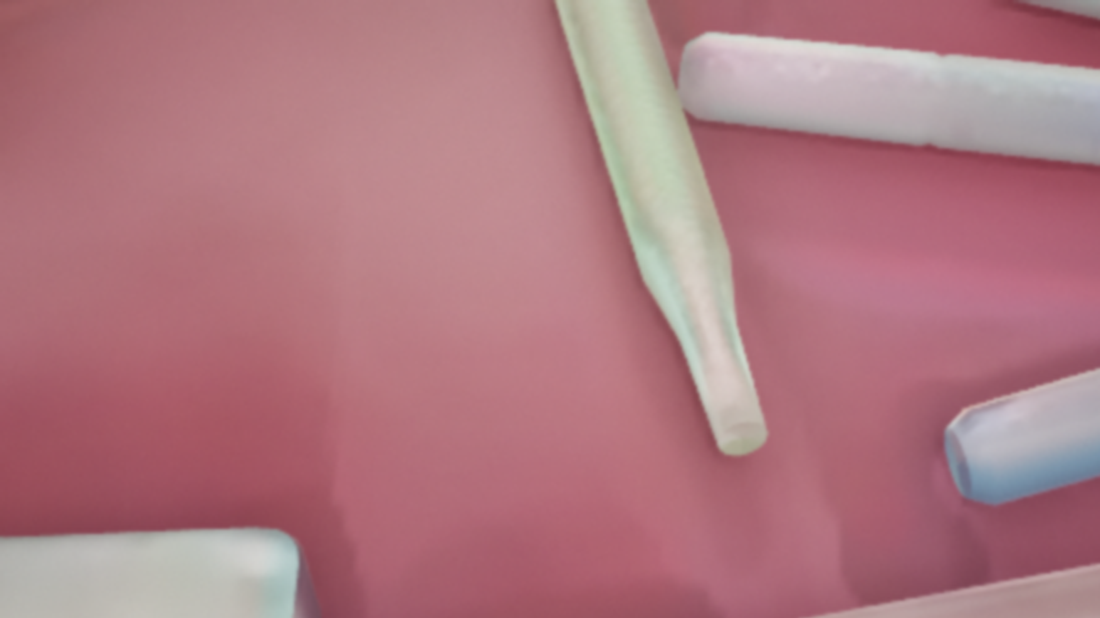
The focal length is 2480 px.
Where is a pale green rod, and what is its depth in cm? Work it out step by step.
Location: (614, 80)
Edge pixels: (628, 234), (714, 207)
Size in the image = √((714 - 628)² + (234 - 207)²) = 90 px
Actual size ≈ 1.1 cm
Depth = focal length × actual size / size in the image = 2480 × 1.1 / 90 = 30.3 cm
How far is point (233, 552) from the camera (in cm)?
26.1
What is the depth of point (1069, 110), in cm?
30.1
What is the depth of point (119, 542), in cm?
26.3
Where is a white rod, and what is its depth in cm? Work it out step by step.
Location: (856, 82)
Edge pixels: (969, 150), (979, 57)
Size in the image = √((979 - 969)² + (150 - 57)²) = 94 px
Actual size ≈ 1.2 cm
Depth = focal length × actual size / size in the image = 2480 × 1.2 / 94 = 31.7 cm
